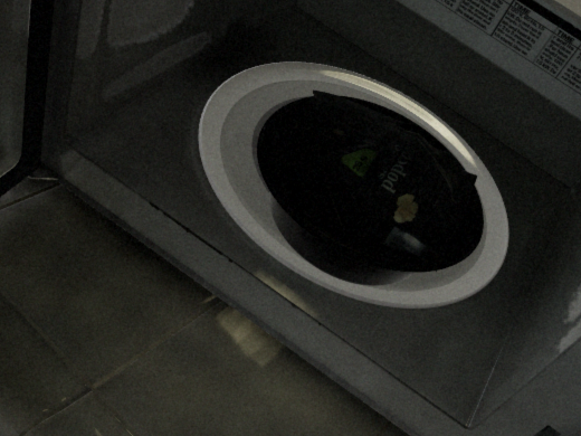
Operator: Give the 3D distance separating the black snack bag located at 410,198 and the surface at 152,380. (in cm)
Robot: 21.0 centimetres
Operator: depth from camera for the black snack bag located at 410,198
(in cm)
Robot: 45.2 centimetres
Operator: Quick one: depth of the surface at 488,26 in cm?
Robot: 30.2 centimetres
Operator: Tell me which of the surface at 11,386 and the surface at 256,60 is more distant from the lens.
Robot: the surface at 256,60
Operator: How much distance separates the camera from the surface at 371,272 in cm?
Robot: 46.8 centimetres
Operator: Tell me the distance from the viewpoint to the surface at 212,204. (in cm)
Robot: 50.0 centimetres
Operator: Give the depth of the surface at 188,221 relative to the camera. (in cm)
Robot: 47.9 centimetres
